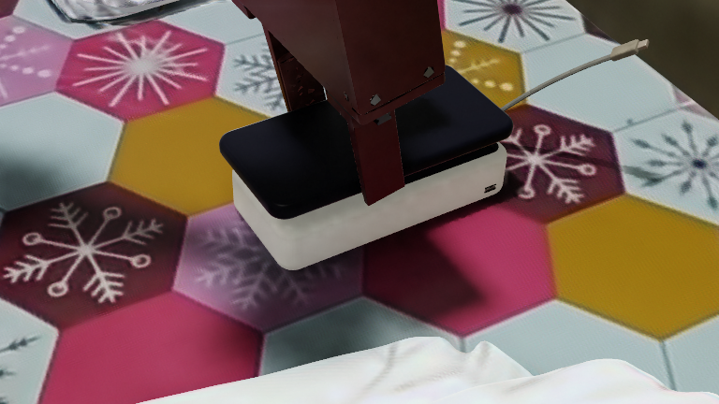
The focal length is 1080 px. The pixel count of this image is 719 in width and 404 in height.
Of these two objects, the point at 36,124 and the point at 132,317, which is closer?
the point at 132,317

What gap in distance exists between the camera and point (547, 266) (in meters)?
0.572

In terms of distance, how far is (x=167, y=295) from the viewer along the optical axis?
54.8 cm

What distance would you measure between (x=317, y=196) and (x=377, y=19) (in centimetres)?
13.2

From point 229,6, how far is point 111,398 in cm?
34.8

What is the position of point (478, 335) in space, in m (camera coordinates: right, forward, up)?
(0.059, 0.534, -0.066)

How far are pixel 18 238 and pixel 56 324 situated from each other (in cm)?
7.0

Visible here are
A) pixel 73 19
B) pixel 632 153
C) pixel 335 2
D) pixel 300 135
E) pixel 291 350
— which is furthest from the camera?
pixel 73 19

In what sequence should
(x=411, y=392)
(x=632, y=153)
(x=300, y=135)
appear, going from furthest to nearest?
(x=632, y=153) > (x=300, y=135) > (x=411, y=392)

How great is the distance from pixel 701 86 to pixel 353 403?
0.402 metres

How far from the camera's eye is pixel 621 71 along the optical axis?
715mm

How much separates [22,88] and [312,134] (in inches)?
8.58

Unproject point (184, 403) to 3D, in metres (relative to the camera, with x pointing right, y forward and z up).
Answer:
(-0.075, 0.467, -0.087)

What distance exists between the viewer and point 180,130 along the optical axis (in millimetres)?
652

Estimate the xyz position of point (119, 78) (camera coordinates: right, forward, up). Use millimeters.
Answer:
(-153, 690, 79)

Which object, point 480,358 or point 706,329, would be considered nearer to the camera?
point 480,358

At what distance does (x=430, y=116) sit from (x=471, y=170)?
37 mm

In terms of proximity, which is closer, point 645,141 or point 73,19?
point 645,141

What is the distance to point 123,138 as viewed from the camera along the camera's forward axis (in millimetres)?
644

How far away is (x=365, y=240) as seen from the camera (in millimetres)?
574

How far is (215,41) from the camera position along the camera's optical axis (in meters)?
0.725

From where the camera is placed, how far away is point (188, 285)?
0.554m

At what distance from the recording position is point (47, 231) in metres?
0.581
